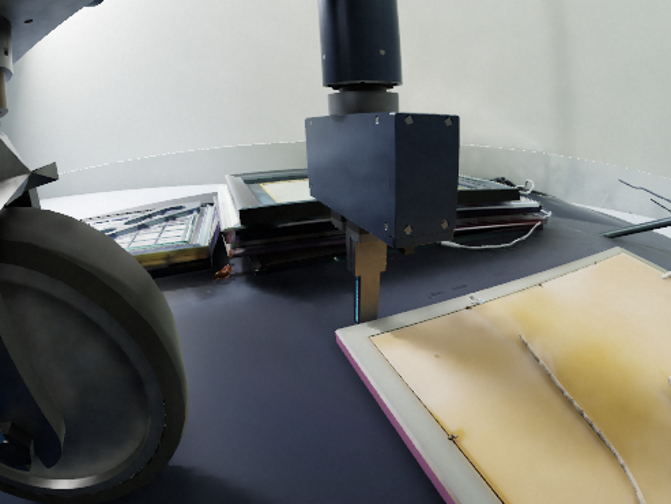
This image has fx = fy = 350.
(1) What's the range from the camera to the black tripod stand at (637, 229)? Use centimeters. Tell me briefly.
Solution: Somewhere near 47.7 cm.
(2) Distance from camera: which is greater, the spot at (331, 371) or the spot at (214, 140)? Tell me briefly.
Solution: The spot at (214, 140).
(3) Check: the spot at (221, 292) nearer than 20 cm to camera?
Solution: no
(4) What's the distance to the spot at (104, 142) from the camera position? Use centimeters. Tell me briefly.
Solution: Somewhere near 117.6 cm.
